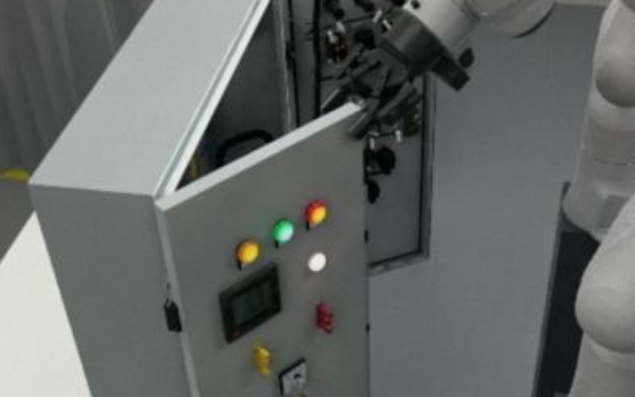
Let me know the depth of the spot at pixel column 371, row 44. Give it in m.
=> approx. 1.74 metres
How far does the camera sit from the spot at pixel column 34, row 341? Give it in m.
=> approx. 2.05 metres
does the spot at pixel column 413, row 183 sit further than 0.9 metres away from the lens
=> yes
Along the viewing direction, how far away is the spot at pixel column 562, row 224? Give it in m.
=> approx. 1.66 metres
